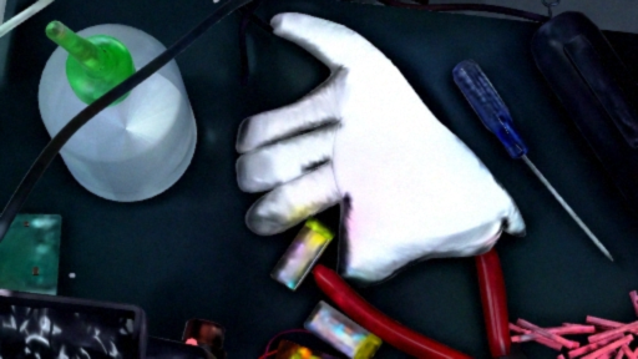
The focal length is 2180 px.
<question>How far is the red-handled pliers located at [415, 344] from me, looking through this camera in inches?</question>
<answer>40.0 in</answer>
<question>Compute the norm of the vector from the spot at pixel [79, 43] to the spot at pixel [637, 283]. (Unit: inches)</question>
<answer>11.6 in</answer>
<question>Check whether the distance from the camera to the spot at pixel [115, 6] is below 100 in. True or false?</question>
<answer>true</answer>
<question>What is the true 3D distance from the red-handled pliers located at [415, 344] to the spot at pixel [379, 281] in inches?</question>
<answer>1.4 in</answer>
<question>Give me the depth of the blue screwdriver located at [469, 71]. (Unit: inches)</question>
<answer>41.2 in</answer>
<question>How far off is the white glove located at [378, 135] from whoever took this picture in inches?</question>
<answer>41.1 in</answer>
<question>Taking 30 in as the threshold, is the spot at pixel [637, 283] beyond it from the camera? True or false?</question>
<answer>true</answer>
